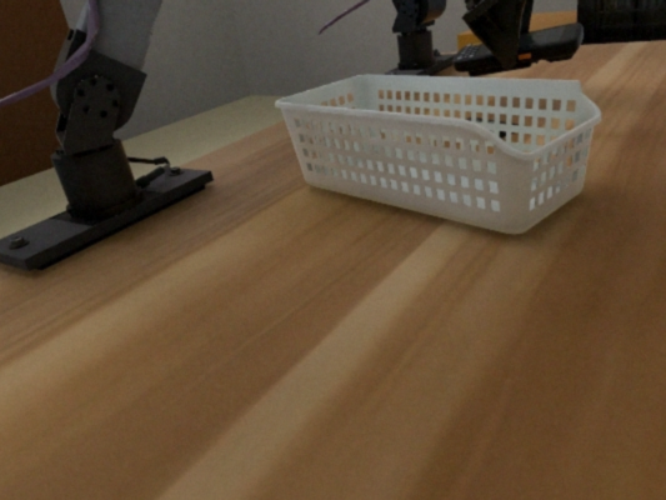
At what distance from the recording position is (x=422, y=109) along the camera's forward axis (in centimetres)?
54.5

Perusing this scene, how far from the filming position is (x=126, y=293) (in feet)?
1.363

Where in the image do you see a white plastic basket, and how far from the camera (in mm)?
(479, 193), 398 mm

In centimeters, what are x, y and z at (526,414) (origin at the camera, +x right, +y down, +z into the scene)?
(8.6, 7.3, 24.5)

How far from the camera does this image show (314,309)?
35.3 cm

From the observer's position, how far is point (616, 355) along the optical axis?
26.9 cm

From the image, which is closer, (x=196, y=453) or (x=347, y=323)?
(x=196, y=453)

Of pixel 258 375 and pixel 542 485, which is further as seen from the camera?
pixel 258 375

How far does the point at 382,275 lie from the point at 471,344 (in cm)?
9.7

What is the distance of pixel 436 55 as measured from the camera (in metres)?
1.074

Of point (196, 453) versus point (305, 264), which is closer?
point (196, 453)

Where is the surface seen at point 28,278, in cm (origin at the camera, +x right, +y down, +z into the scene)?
(-24.7, 2.3, 46.8)

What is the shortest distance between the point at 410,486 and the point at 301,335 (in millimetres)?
126

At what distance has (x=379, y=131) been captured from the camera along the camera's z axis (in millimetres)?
444

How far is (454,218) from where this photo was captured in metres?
0.430

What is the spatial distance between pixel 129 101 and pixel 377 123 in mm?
226

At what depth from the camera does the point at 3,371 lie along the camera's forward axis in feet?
1.140

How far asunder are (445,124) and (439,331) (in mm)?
152
